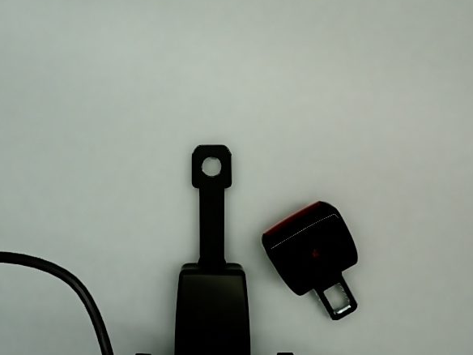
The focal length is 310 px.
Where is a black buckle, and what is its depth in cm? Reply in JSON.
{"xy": [299, 256], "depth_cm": 19.0}
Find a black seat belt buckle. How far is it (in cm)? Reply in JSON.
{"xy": [217, 297], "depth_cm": 19.7}
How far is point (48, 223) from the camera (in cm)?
22.3
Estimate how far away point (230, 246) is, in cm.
22.3
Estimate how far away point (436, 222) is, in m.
0.221
